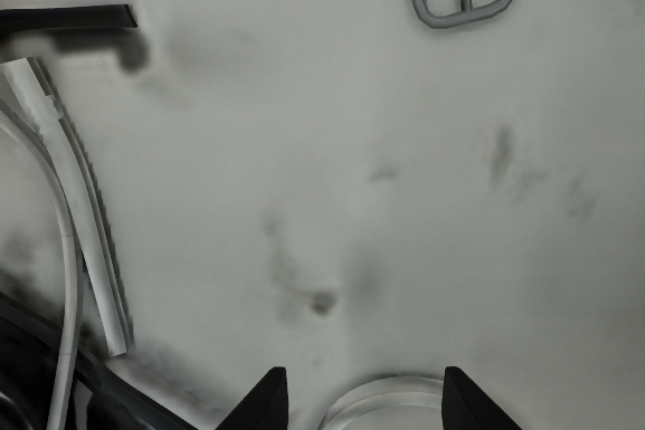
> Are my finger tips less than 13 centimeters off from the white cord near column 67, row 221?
yep
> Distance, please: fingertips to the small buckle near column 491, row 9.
8.8 centimeters
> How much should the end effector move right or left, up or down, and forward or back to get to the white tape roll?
left 0.6 centimeters, then down 3.8 centimeters, then forward 2.6 centimeters
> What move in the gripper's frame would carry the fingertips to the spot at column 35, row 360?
left 9.9 centimeters, then down 1.6 centimeters, then forward 2.6 centimeters
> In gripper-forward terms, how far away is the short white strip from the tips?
3.1 centimeters
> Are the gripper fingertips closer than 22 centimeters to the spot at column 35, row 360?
yep
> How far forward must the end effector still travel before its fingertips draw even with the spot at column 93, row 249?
3.2 centimeters
